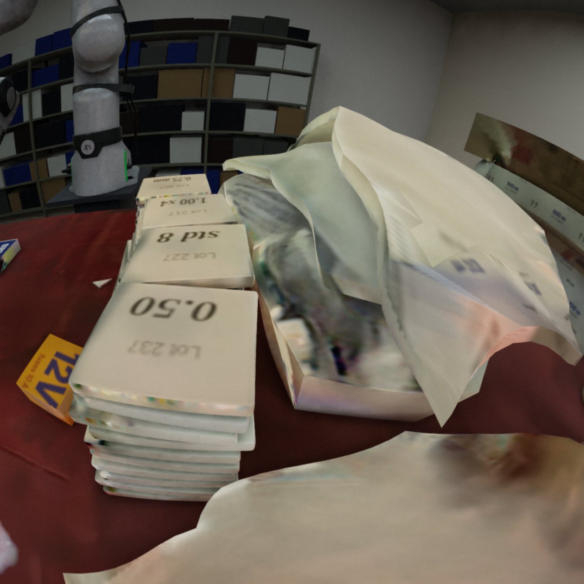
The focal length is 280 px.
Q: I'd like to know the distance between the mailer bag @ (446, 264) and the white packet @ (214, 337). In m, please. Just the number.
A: 0.131
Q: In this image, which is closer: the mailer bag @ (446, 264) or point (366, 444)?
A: mailer bag @ (446, 264)
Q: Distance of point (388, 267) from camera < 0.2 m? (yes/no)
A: yes
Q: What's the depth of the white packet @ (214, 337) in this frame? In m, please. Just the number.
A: 0.136
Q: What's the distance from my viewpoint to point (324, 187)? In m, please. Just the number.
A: 0.218
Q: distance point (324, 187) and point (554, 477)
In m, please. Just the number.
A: 0.271
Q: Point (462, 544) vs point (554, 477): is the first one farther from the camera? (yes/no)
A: no
